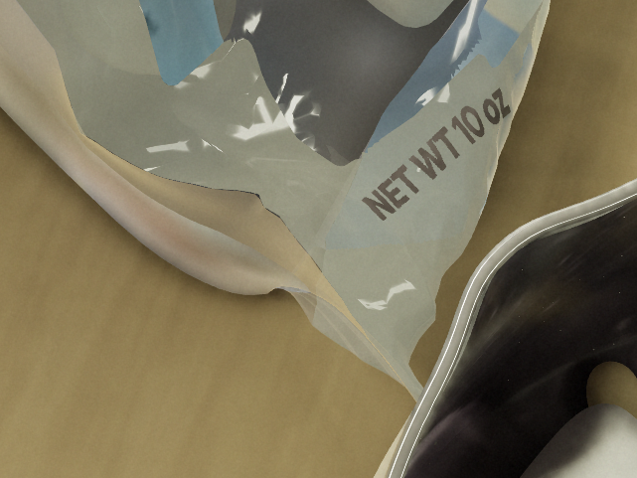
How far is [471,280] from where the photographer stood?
493 millimetres

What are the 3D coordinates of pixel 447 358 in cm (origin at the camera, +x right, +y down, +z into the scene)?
(1.8, 1.6, 48.8)

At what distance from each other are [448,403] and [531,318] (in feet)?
0.065

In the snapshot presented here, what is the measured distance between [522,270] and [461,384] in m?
0.038

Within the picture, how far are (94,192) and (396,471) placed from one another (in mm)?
107

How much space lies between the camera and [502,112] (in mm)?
533

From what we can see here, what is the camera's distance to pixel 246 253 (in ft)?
1.795

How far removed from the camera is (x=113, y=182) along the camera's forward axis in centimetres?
55.6

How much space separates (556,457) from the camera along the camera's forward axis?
1.792ft

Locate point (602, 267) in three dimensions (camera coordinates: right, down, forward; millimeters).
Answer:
(42, 4, 534)

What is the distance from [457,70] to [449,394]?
0.156ft

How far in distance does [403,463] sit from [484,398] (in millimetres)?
84

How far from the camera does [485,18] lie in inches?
20.89

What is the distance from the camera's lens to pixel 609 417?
544 millimetres

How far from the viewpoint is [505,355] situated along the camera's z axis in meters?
0.551

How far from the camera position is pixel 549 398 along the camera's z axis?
56.9 cm

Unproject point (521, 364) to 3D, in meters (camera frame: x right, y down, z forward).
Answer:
(0.032, 0.020, 0.564)

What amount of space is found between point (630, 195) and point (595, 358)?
76 mm
